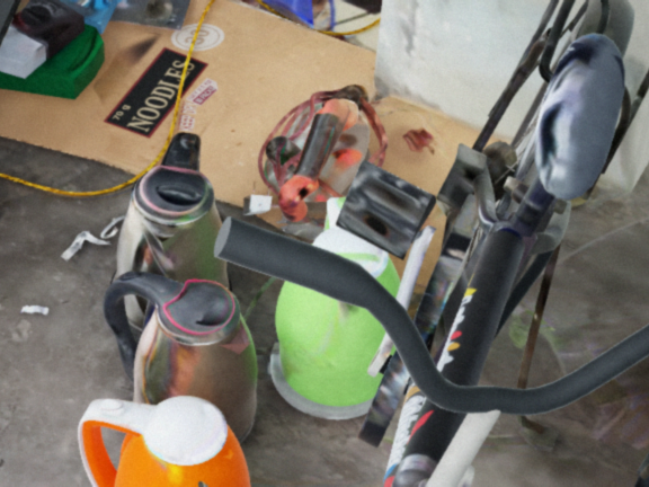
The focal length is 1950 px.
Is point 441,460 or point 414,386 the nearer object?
point 441,460

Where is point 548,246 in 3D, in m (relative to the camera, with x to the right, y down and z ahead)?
(0.240, 0.003, 2.097)

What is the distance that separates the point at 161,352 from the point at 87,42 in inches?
27.86

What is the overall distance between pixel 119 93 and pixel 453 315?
0.831 metres

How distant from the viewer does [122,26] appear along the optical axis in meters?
2.961

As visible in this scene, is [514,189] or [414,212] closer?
[514,189]

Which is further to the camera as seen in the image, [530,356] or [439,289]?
[530,356]

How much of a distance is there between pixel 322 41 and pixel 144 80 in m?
0.284

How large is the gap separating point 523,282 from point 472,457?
0.753 m

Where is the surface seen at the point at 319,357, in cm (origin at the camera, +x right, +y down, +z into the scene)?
(-0.6, 14.1, 240.1)

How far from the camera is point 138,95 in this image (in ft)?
9.388

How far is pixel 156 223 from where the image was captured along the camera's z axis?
2405mm

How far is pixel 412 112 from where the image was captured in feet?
9.430

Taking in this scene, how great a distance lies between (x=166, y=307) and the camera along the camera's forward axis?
232.5 cm

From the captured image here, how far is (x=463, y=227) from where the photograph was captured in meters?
2.276

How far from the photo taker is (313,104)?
2.730 m

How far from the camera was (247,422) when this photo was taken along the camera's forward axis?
2.432 metres
